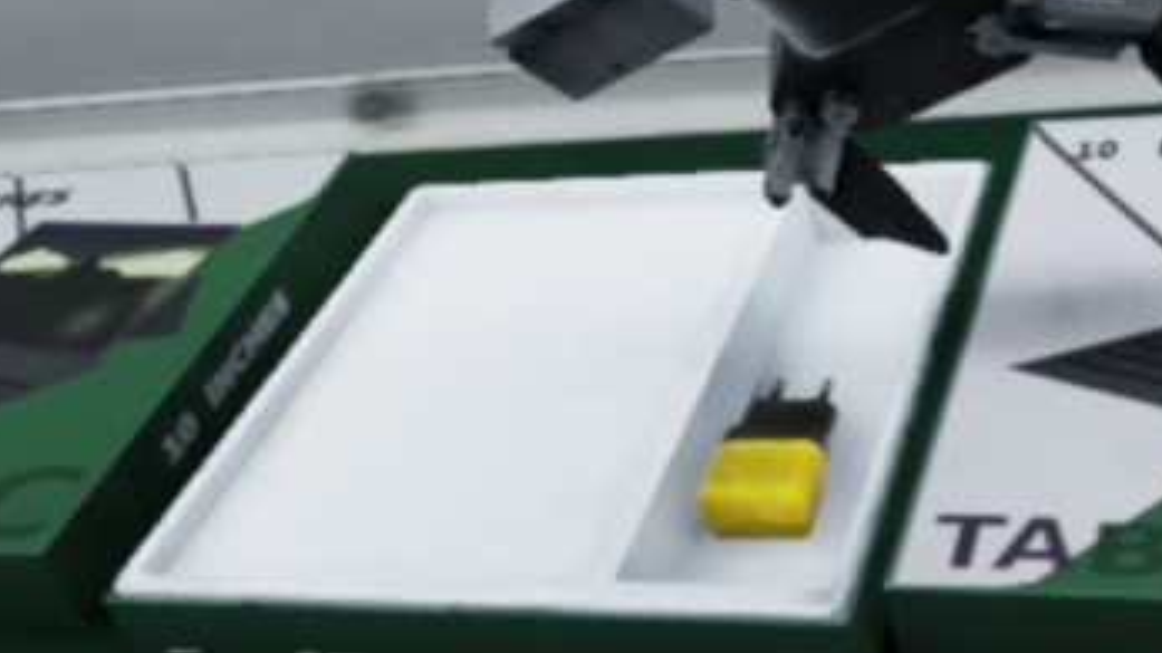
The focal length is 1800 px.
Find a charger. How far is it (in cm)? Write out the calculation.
Position in the image: (781, 457)
Opposite edges: (720, 440), (830, 477)
Size in the image = √((830 - 720)² + (477 - 440)²) = 116 px
Real size ≈ 4.0 cm
Distance from the camera = focal length · real size / size in the image = 1800 · 4.0 / 116 = 62.1 cm
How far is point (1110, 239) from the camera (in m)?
0.65
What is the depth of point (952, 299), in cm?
65.2
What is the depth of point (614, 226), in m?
0.75
